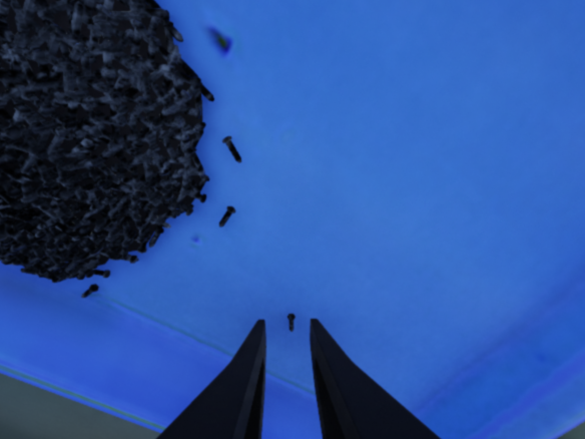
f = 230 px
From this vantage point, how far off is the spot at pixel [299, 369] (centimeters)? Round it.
Around 12 cm.
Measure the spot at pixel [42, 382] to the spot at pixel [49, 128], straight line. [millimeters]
Just about 96 mm.
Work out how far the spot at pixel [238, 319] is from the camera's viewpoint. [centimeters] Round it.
I'd estimate 11 cm.
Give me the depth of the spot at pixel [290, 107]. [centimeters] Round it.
It's 8 cm away.
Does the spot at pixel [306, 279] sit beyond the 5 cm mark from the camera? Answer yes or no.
Yes.
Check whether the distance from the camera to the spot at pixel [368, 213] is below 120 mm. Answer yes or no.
Yes.
